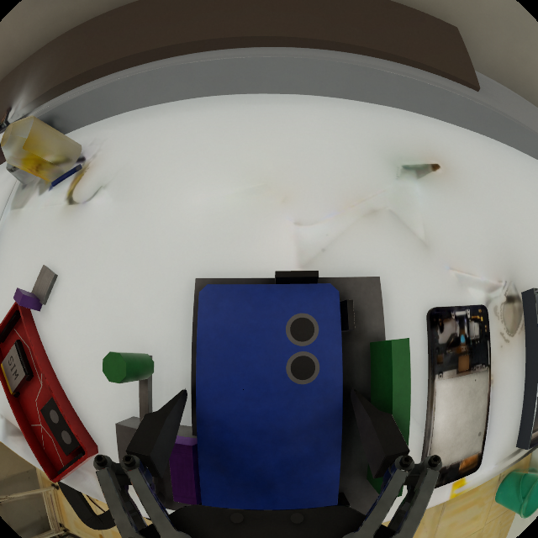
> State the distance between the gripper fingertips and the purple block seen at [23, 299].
about 23.3 cm
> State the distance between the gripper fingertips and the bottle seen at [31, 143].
about 34.2 cm
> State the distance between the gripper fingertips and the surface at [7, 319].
about 28.0 cm
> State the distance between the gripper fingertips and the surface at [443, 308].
about 15.1 cm
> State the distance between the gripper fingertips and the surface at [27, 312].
about 25.0 cm
